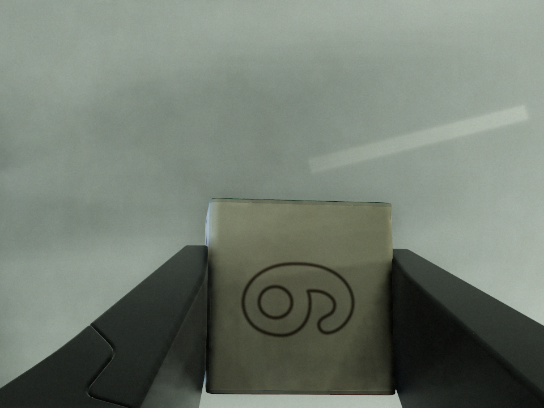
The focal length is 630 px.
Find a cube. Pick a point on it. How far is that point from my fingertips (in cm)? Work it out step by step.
Where the fingertips would meet: pixel (281, 275), depth: about 11.0 cm
Cube: pixel (335, 281), depth: about 10.0 cm
Forward = object depth - fingertip depth = 10.0 - 11.0 = -1.0 cm
Right of the fingertips: about 0.8 cm
Down from the fingertips: about 0.0 cm
Straight-line distance = sqrt(forward^2 + right^2 + down^2) = sqrt((-1.0)^2 + 0.8^2 + 0.0^2) = 1.3 cm
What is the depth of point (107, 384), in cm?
6.2
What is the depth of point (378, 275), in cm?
10.0
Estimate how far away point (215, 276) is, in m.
0.098
